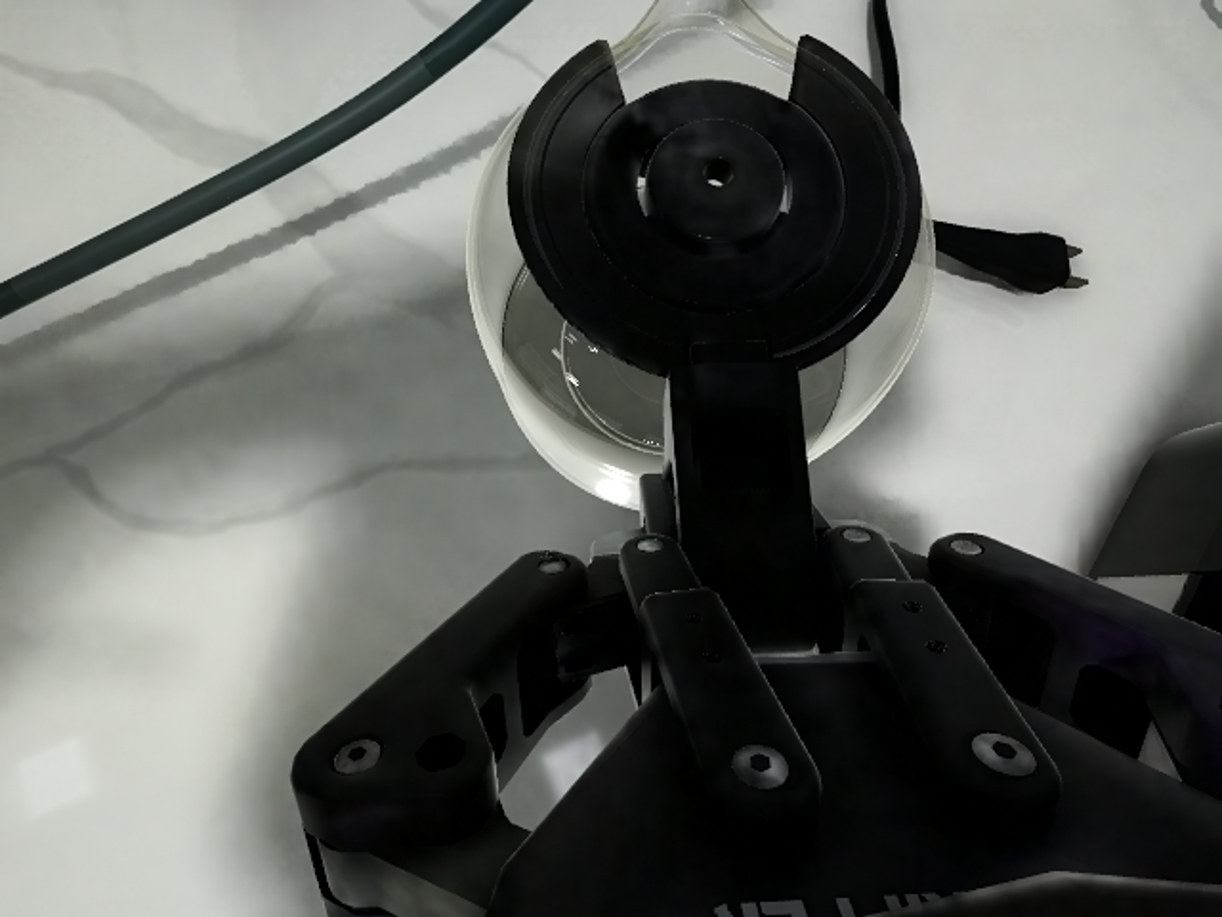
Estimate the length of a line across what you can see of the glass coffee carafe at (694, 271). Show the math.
True size ≈ 12.8 cm
Endpoints: (616, 504), (776, 30)
Apparent size = sqrt((776 - 616)^2 + (504 - 30)^2) = 500 px
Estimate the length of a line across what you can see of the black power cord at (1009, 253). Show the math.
True size ≈ 1.8 cm
Endpoints: (1006, 284), (1012, 233)
Apparent size = sqrt((1012 - 1006)^2 + (284 - 233)^2) = 51 px
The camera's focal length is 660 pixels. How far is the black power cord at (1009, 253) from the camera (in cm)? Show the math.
Depth = focal length * true size / apparent size = 660 * 1.8 / 51 = 23.3 cm
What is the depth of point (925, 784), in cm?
7.4
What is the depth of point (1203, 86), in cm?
27.0
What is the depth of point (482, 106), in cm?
26.4
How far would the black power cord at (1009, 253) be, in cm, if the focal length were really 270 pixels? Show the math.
Depth = focal length * true size / apparent size = 270 * 1.8 / 51 = 9.5 cm
